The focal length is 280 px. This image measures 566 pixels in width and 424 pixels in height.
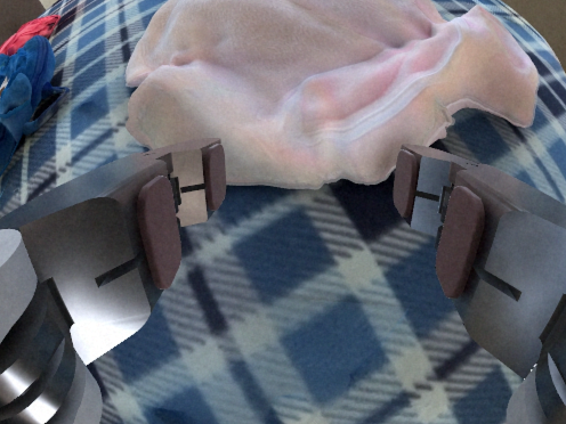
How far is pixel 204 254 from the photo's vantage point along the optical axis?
0.170 metres

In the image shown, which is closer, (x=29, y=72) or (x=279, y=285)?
(x=279, y=285)

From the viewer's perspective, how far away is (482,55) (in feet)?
0.450

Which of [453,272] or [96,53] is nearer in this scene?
[453,272]

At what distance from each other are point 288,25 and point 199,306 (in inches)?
8.19

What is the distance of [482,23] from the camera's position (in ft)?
0.503

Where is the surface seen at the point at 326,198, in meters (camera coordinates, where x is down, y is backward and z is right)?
(-0.009, -0.178, 0.028)

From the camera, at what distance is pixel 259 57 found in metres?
0.189

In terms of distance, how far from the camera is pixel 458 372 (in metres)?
0.132

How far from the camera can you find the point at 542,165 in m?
0.179

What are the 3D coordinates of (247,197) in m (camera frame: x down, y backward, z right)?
(-0.009, -0.181, -0.024)

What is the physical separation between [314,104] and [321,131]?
2.1 cm

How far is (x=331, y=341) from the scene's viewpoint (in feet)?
0.483

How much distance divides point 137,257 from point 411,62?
17.6 centimetres

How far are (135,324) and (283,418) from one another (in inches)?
4.89

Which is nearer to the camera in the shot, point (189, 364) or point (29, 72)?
point (189, 364)

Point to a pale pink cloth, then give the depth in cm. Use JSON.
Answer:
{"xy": [397, 80], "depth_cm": 15.4}

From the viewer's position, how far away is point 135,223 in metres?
0.059
